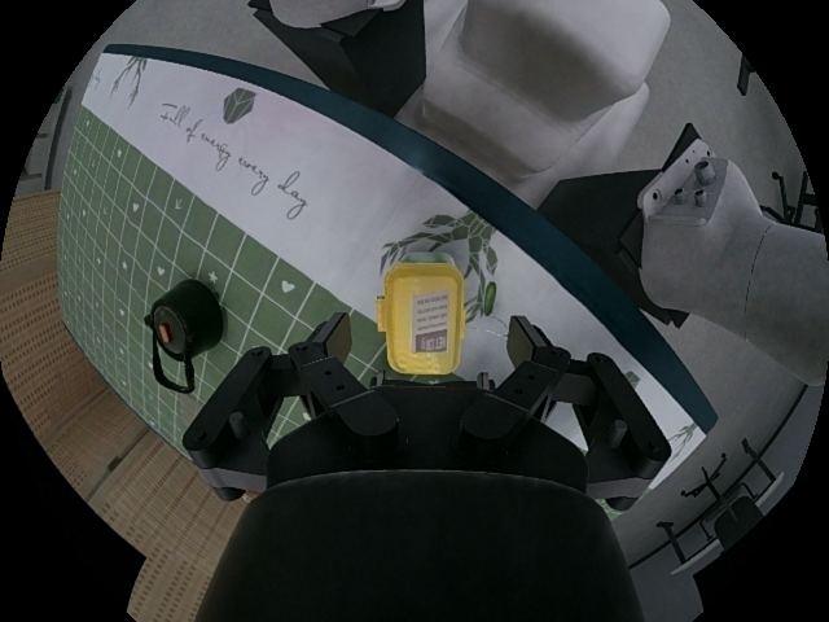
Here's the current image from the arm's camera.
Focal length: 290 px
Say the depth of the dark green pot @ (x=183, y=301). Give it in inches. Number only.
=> 9.4
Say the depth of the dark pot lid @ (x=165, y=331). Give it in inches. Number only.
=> 9.0
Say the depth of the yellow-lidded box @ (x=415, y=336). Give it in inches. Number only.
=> 8.2
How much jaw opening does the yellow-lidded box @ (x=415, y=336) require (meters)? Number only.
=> 0.066
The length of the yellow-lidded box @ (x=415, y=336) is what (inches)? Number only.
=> 3.9
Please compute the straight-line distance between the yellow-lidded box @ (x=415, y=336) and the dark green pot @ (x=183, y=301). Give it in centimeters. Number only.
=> 25.2
